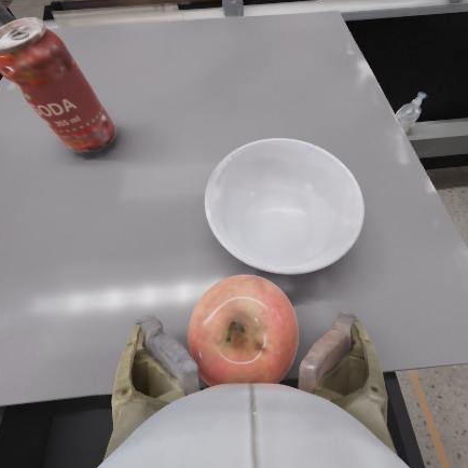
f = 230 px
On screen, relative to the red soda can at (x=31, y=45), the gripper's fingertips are lower.
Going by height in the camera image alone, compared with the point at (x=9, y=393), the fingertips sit higher.
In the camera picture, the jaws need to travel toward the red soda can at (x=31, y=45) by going up.
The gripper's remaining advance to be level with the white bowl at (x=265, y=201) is 8 cm.
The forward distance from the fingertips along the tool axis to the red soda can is 4 cm.
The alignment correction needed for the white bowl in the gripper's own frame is 2 cm right and 9 cm up.
